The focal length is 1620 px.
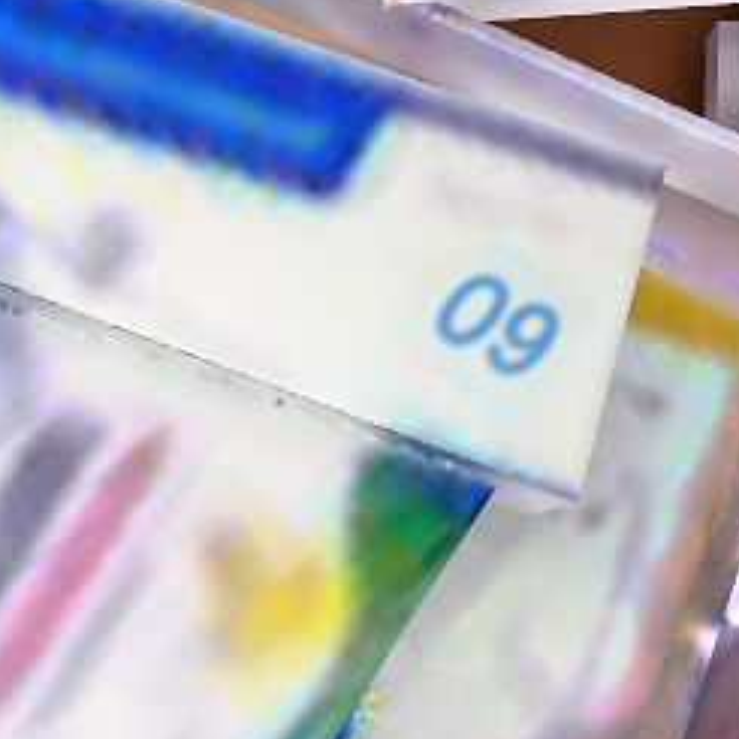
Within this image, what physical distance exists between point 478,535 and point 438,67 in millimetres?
73

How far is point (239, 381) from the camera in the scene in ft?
0.674

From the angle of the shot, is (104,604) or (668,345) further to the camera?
(668,345)

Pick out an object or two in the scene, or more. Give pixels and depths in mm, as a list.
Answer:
- white box (179, 203): 205 mm

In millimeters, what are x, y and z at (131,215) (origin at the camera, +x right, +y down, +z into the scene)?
(-30, -19, 204)

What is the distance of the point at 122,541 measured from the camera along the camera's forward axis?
0.204 m

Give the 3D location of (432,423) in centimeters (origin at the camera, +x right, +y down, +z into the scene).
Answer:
(0.8, 0.7, 20.3)

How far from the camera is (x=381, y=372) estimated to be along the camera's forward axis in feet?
0.668

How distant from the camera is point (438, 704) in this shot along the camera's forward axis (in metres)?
0.245

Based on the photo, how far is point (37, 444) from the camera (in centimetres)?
20.5

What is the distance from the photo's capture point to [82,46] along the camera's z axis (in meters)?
0.206

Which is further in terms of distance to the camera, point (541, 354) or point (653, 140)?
point (653, 140)

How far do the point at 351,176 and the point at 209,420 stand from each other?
0.118ft

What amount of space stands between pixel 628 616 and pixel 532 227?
2.82 inches

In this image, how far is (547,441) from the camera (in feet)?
0.669

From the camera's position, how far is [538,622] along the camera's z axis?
0.248 meters

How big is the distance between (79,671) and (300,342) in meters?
0.048
